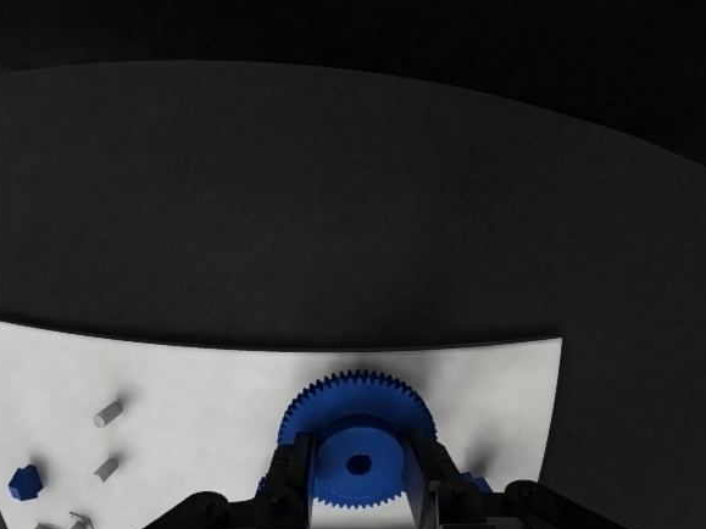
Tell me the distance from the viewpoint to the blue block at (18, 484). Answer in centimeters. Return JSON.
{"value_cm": 14.2}
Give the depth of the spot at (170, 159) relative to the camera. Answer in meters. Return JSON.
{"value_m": 0.165}
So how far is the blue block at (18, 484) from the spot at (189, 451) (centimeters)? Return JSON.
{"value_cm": 13.0}
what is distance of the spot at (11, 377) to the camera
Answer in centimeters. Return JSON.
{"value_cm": 15.9}
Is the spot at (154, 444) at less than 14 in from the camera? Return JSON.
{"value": true}
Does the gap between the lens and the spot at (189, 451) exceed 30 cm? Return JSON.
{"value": false}
